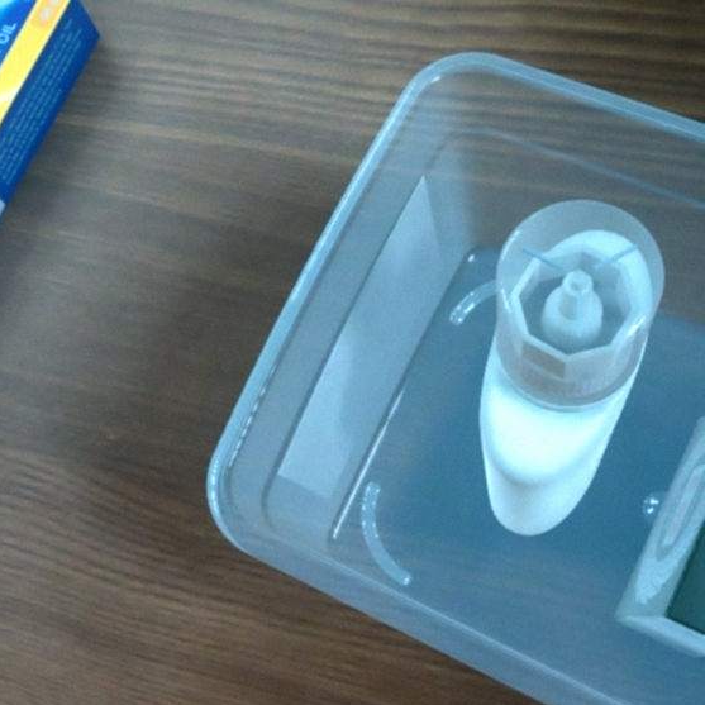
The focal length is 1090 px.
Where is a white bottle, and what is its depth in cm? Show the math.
Position in the image: (530, 499)
Opposite edges: (479, 411), (607, 441)
Size in the image = sqrt((607 - 479)**2 + (441 - 411)**2) = 131 px
Physical size ~ 2.9 cm
Distance = focal length * physical size / size in the image = 1090 * 2.9 / 131 = 24.1 cm
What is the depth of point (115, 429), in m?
0.356
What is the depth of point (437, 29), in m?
0.371
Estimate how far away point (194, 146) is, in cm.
37.7
